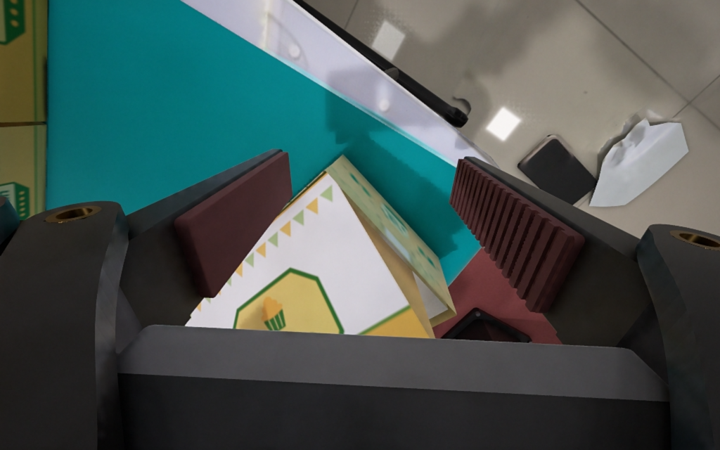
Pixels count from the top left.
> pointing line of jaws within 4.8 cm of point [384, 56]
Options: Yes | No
No
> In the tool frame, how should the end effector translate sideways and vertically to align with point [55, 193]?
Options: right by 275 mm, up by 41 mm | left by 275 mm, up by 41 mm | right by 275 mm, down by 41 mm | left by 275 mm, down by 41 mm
left by 275 mm, down by 41 mm
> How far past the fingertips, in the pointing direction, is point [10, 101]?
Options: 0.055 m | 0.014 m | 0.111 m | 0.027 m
0.055 m
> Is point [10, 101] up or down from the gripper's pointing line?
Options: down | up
up
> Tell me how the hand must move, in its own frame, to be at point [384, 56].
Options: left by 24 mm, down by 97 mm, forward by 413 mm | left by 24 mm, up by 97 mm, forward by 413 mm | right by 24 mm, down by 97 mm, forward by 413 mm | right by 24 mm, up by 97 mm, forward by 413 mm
right by 24 mm, up by 97 mm, forward by 413 mm
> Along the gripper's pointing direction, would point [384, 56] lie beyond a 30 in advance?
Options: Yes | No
No
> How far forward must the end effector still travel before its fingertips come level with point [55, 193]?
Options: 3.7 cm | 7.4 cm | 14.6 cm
7.4 cm
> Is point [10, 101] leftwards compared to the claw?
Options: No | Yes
Yes
